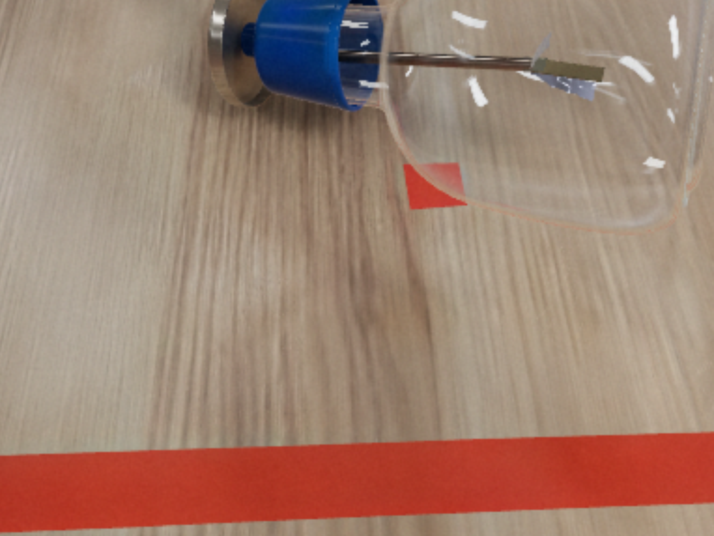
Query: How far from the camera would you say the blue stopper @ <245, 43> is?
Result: Maybe 0.305 m.
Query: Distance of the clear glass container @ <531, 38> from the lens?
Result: It's 0.229 m away.
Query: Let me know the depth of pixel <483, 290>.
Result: The camera is 0.284 m from pixel <483, 290>.
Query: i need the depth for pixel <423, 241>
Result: I'd say 0.294 m.
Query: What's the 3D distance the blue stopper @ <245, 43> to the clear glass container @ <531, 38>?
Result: Around 0.114 m, point to point.
